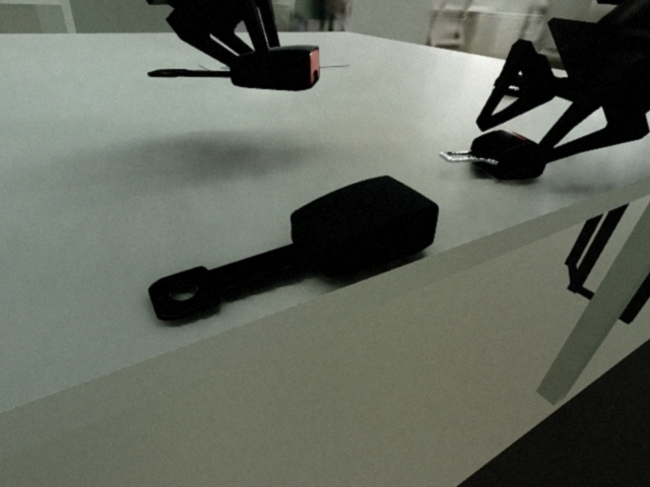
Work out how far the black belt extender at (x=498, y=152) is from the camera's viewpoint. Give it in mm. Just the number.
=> 335
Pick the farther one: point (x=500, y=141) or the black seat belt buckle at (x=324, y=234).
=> point (x=500, y=141)
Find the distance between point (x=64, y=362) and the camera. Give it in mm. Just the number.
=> 151
